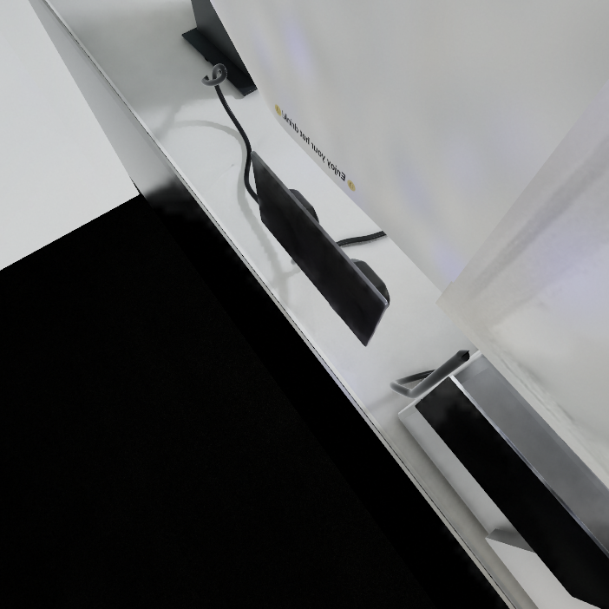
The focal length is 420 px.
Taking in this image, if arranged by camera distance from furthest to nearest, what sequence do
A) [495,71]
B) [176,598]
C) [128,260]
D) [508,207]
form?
[128,260]
[176,598]
[508,207]
[495,71]

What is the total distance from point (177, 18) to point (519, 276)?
2.678 feet

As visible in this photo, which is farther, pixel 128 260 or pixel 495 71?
pixel 128 260

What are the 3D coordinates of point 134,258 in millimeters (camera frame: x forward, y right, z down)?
(1561, -641, -172)

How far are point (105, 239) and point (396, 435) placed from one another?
1489 millimetres

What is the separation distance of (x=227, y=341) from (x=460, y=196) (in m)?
1.342

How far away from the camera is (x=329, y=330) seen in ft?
1.640

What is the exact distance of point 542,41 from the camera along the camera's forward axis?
0.092 m

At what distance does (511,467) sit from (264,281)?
0.358 metres

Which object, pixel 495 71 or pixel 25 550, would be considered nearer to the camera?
pixel 495 71

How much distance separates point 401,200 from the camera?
0.172 meters

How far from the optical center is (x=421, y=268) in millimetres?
191

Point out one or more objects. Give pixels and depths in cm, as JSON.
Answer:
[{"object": "power cord", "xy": [430, 377], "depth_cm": 28.2}, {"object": "dark rectangular panel", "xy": [517, 485], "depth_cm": 23.3}]

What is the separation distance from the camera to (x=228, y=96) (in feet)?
2.136

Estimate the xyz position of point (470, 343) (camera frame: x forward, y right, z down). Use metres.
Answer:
(0.494, 0.196, 0.046)

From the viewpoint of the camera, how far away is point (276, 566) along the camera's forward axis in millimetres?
1174

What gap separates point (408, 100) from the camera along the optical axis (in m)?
0.136

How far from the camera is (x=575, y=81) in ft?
0.300
